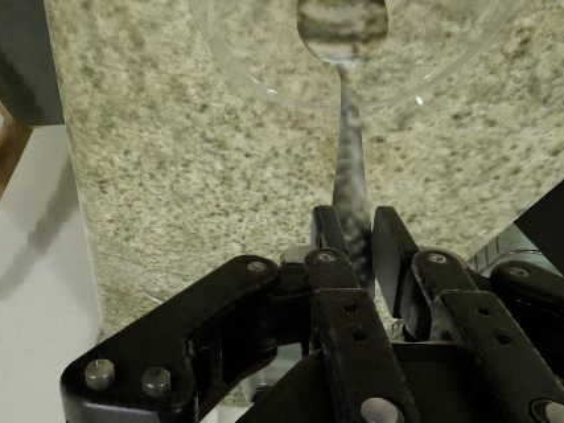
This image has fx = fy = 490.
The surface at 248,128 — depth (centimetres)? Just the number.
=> 45.0
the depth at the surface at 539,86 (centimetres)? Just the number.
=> 40.5
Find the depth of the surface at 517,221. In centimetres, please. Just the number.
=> 63.7
